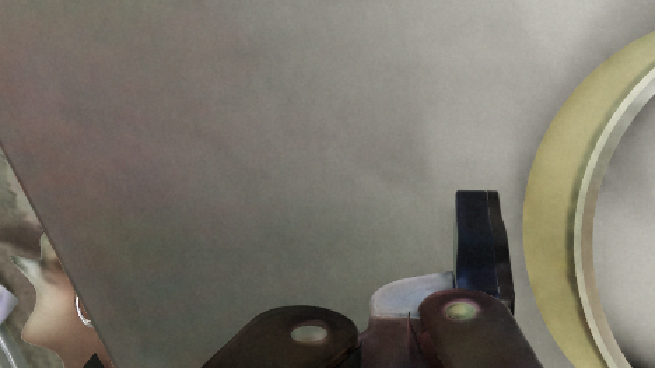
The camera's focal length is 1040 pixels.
### What depth does the camera see pixel (x=346, y=9) at?
around 0.195 meters

### How much distance separates the camera from pixel (x=573, y=37)?
around 0.193 meters

### what depth is pixel (x=622, y=93) at
around 0.173 meters

### Guess how far pixel (x=358, y=179) is from the lens.
around 0.201 meters

### Tell me the distance from the viewpoint to pixel (x=636, y=6).
around 0.191 meters

### In the actual world, pixel (x=573, y=37) is how far from pixel (x=346, y=9)?
around 0.043 meters

### Pixel (x=358, y=179) and pixel (x=494, y=153): distance?
around 0.027 meters

### Compute the depth of pixel (x=515, y=143) in camera coordinates.
around 0.198 meters

